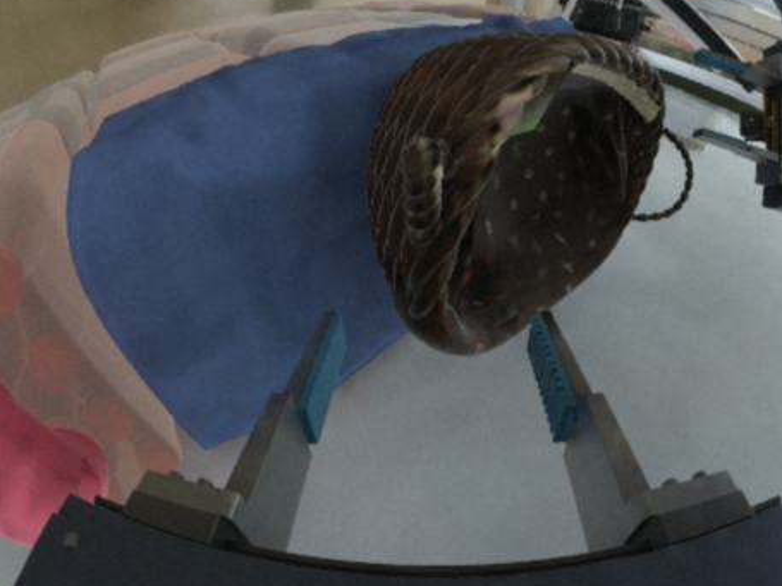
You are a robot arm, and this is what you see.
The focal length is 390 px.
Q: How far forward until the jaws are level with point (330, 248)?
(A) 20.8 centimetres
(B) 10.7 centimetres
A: B
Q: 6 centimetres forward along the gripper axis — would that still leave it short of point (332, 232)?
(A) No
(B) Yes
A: B
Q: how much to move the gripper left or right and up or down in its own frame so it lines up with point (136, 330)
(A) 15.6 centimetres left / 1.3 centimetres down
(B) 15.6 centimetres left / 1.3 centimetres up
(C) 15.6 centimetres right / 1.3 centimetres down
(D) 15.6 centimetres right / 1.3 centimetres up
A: A
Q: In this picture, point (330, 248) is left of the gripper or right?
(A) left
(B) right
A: A
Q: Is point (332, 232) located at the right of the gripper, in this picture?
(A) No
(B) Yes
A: A
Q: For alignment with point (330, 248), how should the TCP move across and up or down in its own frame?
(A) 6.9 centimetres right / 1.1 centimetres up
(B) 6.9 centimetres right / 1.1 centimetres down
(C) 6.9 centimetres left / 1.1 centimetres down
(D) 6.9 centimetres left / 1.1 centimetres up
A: C
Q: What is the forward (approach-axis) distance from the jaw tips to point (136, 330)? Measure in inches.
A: 0.4 inches
